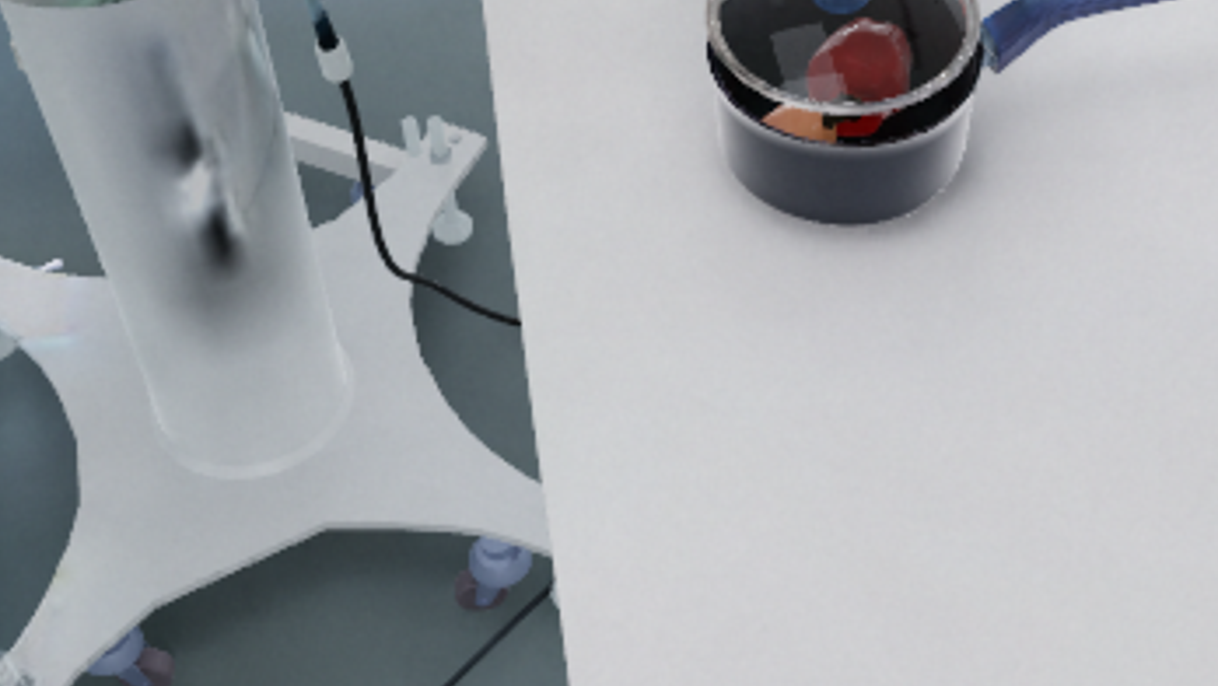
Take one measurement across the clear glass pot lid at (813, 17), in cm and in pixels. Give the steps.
True span ≈ 17.0 cm
Endpoints: (704, 17), (979, 17)
Span in the image = 979 - 704 = 275 px
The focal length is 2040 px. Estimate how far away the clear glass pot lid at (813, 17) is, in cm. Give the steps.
Depth = focal length × true span / span in the image = 2040 × 17.0 / 275 = 126.1 cm
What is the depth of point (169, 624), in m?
1.930
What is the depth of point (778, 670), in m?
1.083
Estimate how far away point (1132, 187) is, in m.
1.323
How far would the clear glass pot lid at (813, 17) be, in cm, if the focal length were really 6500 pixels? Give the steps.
Depth = focal length × true span / span in the image = 6500 × 17.0 / 275 = 401.8 cm
